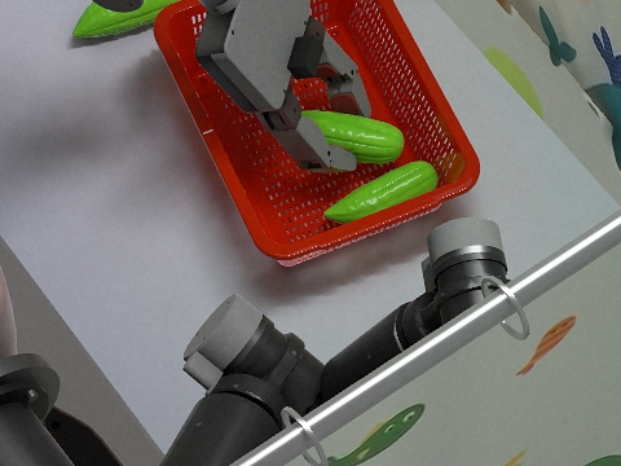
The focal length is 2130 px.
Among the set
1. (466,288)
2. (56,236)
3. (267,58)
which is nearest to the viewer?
(466,288)

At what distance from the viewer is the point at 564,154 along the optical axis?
7.970 ft

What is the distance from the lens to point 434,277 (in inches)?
66.77

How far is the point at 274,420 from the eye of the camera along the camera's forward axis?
1782mm

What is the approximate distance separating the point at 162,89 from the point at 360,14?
245mm

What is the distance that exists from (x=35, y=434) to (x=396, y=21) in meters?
0.82

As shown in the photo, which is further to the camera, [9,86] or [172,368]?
[9,86]

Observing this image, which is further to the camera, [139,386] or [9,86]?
[9,86]

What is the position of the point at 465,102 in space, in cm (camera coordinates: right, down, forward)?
(17.9, -15.0, 245.9)

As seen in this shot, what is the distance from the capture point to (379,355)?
68.25 inches

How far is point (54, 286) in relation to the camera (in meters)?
2.34

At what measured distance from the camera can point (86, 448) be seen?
2.78 metres

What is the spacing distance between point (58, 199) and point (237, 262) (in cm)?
21.6

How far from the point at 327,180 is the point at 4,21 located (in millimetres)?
435

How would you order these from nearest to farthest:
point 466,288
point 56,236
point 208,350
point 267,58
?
point 466,288 → point 208,350 → point 267,58 → point 56,236

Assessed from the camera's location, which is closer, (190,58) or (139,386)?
(139,386)

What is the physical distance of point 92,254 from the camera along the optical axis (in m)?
2.36

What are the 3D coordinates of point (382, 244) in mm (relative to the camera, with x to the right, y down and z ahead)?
(80, 12, 2373)

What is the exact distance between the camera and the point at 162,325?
2.32 meters

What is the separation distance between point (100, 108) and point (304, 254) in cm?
35.0

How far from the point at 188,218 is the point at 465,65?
37.8 cm

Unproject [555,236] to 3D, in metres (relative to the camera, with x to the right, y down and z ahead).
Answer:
(0.275, 0.004, 2.381)

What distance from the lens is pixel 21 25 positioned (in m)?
2.50
